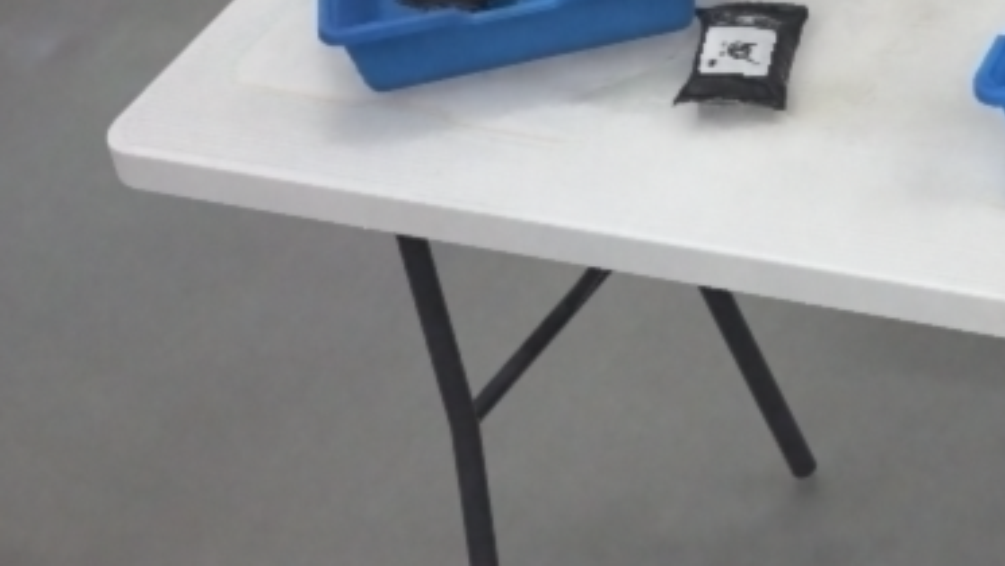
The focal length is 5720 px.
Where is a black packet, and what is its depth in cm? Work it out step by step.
Location: (739, 74)
Opposite edges: (697, 47), (791, 69)
Span in the image = √((791 - 697)² + (69 - 47)²) = 97 px
Actual span ≈ 7.6 cm
Depth = focal length × actual span / span in the image = 5720 × 7.6 / 97 = 448.2 cm
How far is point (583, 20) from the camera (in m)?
4.587
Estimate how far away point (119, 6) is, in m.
6.310
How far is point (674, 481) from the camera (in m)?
5.382
